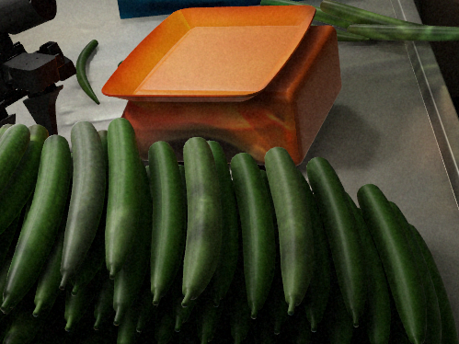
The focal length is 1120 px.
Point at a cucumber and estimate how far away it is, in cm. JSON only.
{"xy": [338, 222], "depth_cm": 104.5}
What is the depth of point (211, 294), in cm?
91.9
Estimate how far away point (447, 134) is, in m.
1.380
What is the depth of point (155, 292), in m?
0.885
